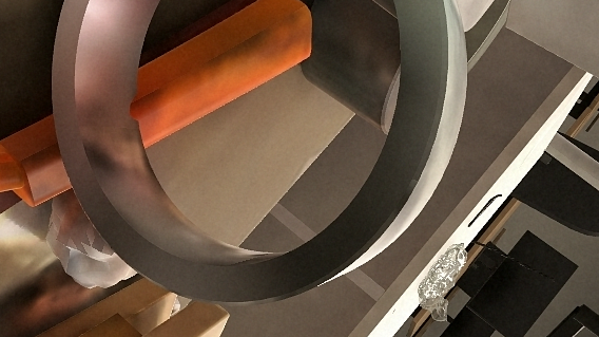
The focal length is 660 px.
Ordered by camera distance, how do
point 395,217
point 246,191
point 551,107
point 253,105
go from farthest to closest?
point 551,107
point 246,191
point 253,105
point 395,217

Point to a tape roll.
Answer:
[126, 0]

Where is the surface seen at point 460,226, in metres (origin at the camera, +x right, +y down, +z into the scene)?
(0.131, 0.048, 0.543)

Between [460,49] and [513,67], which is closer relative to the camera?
[460,49]

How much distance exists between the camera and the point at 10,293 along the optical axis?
213 mm

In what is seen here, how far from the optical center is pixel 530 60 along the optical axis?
0.579 metres

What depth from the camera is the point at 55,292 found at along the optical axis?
0.769ft

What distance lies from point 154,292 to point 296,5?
138 millimetres

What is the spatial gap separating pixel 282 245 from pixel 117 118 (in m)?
0.385

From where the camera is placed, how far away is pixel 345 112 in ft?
1.262

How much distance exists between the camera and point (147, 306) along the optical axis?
0.885ft

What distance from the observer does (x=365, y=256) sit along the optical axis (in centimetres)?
13.3

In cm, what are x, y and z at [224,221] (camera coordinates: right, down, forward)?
(-3.9, 2.7, 33.8)

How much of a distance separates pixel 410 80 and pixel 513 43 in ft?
1.644

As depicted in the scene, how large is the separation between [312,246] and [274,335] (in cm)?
40.9

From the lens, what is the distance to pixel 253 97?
10.91 inches

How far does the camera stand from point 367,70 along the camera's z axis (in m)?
0.260

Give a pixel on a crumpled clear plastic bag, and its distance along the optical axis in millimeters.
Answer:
[453,261], 558 millimeters

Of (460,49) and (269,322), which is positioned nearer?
(460,49)
